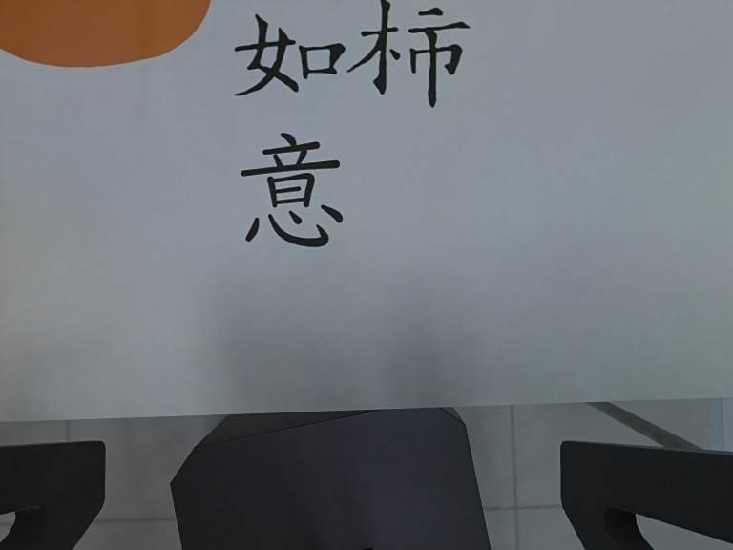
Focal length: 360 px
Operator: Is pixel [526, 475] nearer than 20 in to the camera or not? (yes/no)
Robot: no
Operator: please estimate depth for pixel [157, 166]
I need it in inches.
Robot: 9.8 in
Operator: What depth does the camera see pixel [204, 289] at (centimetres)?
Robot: 24.7 cm
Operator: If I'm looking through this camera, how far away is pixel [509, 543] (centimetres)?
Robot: 96.9 cm
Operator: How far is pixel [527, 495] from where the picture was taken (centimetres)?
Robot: 97.2 cm
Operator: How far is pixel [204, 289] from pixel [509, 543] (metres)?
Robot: 1.124 m
